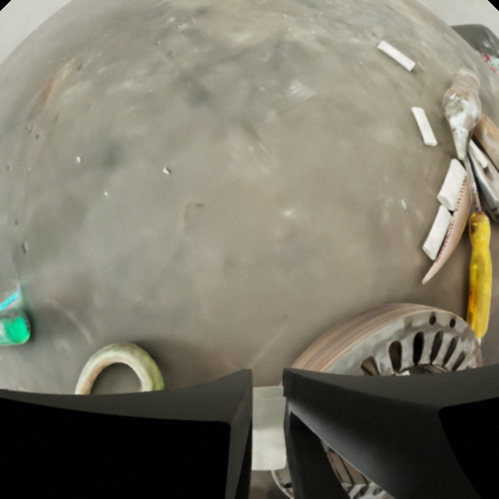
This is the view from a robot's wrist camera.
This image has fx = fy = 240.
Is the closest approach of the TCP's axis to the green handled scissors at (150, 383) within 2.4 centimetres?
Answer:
no
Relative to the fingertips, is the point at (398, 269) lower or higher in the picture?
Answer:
higher
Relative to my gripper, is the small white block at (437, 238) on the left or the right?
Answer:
right
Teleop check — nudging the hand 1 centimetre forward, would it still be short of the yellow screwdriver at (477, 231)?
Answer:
yes
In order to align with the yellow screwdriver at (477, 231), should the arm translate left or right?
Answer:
right
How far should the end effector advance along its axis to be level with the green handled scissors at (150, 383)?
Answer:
3.3 centimetres
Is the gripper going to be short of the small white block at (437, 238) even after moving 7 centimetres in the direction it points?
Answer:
no
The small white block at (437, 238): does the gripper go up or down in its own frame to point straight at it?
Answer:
up
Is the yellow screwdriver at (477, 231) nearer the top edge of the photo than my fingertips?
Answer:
yes
